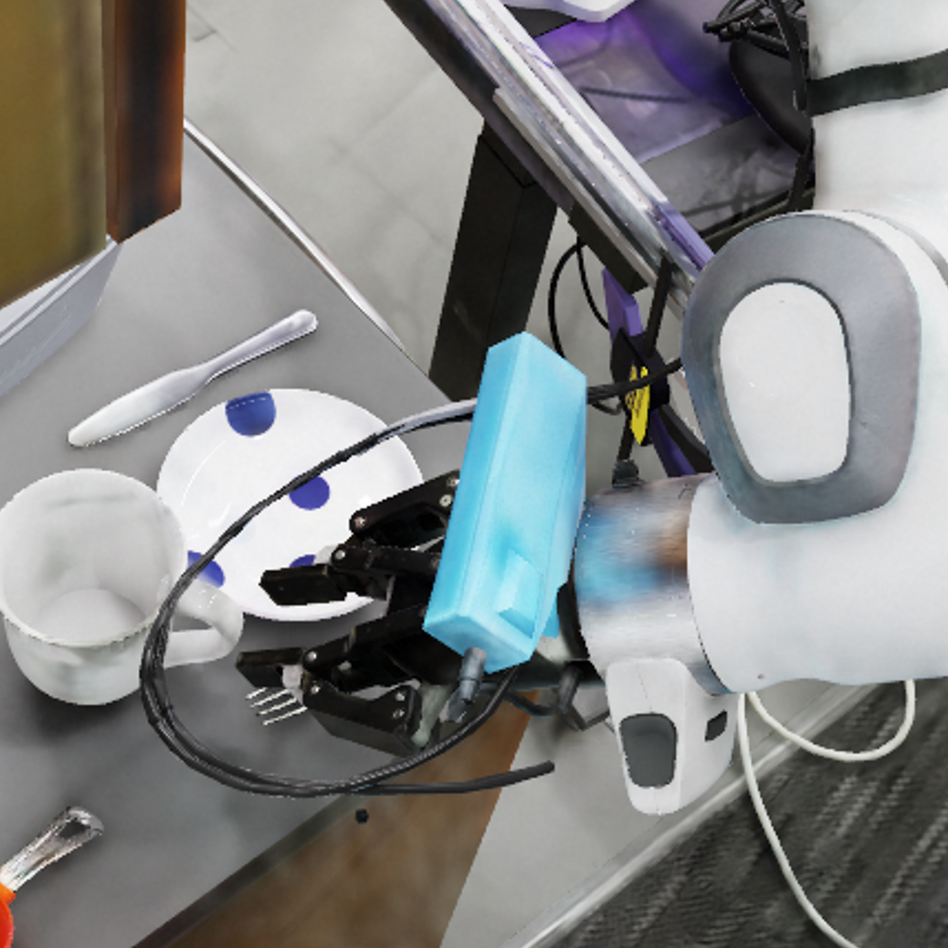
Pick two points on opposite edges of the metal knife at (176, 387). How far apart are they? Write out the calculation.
Physical size ≈ 15.7 cm
Edges: (68, 441), (315, 318)
Apparent size = √((315 - 68)² + (441 - 318)²) = 276 px
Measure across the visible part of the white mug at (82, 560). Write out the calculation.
Physical size ≈ 10.8 cm
Edges: (33, 683), (118, 472)
Apparent size = √((118 - 33)² + (683 - 472)²) = 227 px
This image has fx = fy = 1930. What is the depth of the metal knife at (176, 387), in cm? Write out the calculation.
Depth = focal length · physical size / apparent size = 1930 · 15.7 / 276 = 109.8 cm
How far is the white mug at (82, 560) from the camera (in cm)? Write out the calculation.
Depth = focal length · physical size / apparent size = 1930 · 10.8 / 227 = 91.8 cm
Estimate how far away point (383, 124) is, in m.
2.310
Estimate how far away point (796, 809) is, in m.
1.873
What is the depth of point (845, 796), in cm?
188.1
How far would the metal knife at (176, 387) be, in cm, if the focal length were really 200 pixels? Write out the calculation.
Depth = focal length · physical size / apparent size = 200 · 15.7 / 276 = 11.4 cm
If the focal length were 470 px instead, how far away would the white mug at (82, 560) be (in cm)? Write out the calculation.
Depth = focal length · physical size / apparent size = 470 · 10.8 / 227 = 22.4 cm
